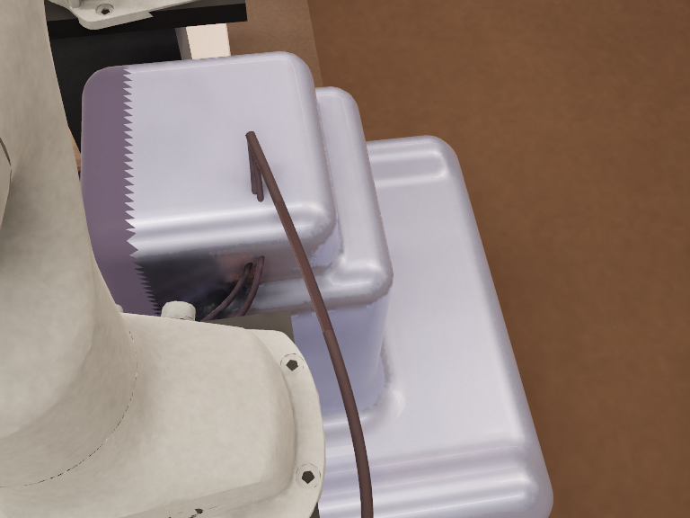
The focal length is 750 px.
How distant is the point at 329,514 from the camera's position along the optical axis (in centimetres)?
82.9

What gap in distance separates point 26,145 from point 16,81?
0.084ft

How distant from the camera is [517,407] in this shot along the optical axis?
0.922m

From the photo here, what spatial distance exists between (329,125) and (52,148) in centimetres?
47.1

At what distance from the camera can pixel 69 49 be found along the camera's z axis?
751 mm

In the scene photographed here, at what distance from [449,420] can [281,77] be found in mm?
469

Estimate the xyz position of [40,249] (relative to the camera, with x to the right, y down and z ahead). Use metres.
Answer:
(-0.119, -0.004, 0.293)

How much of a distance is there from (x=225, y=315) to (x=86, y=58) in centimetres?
32.2

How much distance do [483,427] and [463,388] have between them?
54mm

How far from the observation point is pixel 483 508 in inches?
33.28

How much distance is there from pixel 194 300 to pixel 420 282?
16.47 inches

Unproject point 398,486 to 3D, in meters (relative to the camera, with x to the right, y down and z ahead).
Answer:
(0.061, 0.257, 0.848)

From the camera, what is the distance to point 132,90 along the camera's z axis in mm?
648

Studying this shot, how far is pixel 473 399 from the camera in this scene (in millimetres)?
921

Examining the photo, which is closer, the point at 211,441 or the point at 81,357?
the point at 81,357

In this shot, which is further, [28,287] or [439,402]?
[439,402]

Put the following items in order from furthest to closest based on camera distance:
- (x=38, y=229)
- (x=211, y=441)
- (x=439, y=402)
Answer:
(x=439, y=402), (x=211, y=441), (x=38, y=229)

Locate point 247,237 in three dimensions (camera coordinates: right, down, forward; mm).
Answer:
(-77, -17, 590)

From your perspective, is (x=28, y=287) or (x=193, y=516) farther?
(x=193, y=516)

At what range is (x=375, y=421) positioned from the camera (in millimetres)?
900

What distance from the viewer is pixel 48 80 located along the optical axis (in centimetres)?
26.6

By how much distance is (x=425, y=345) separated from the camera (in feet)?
3.132

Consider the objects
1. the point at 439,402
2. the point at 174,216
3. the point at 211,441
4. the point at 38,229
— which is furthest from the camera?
the point at 439,402
